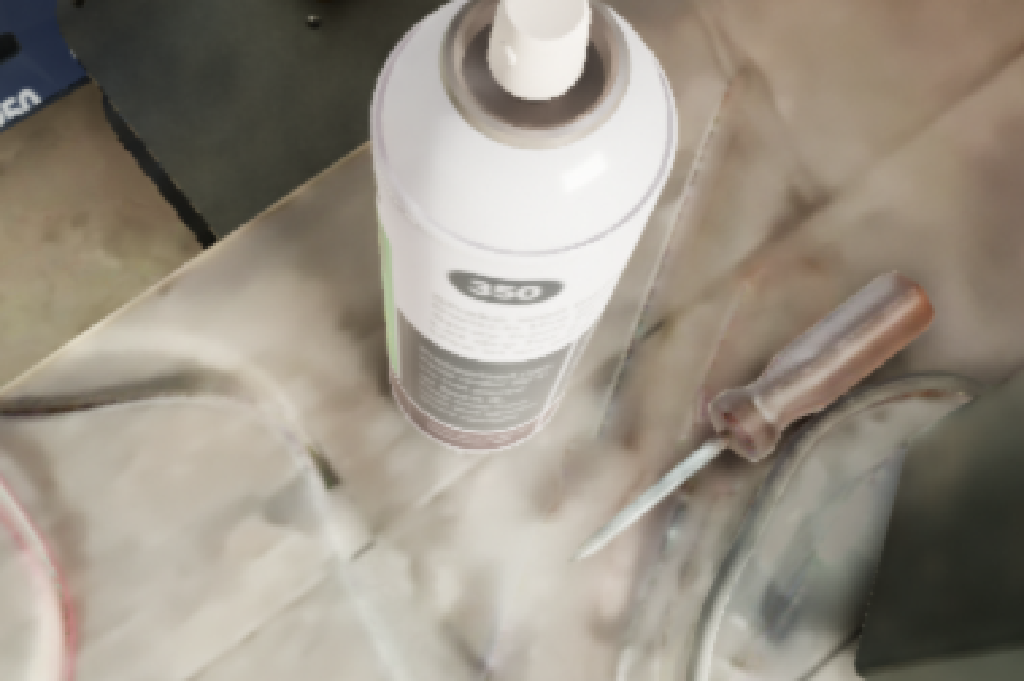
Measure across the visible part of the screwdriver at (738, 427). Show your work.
Real size ≈ 13.4 cm
Opposite edges: (570, 560), (921, 284)
Apparent size = √((921 - 570)² + (560 - 284)²) = 447 px
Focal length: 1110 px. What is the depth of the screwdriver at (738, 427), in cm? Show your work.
Depth = focal length × real size / apparent size = 1110 × 13.4 / 447 = 33.3 cm
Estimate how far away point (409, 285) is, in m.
0.23
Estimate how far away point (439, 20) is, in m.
0.19
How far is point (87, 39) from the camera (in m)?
0.90
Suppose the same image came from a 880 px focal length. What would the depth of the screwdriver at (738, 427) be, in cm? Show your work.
Depth = focal length × real size / apparent size = 880 × 13.4 / 447 = 26.4 cm
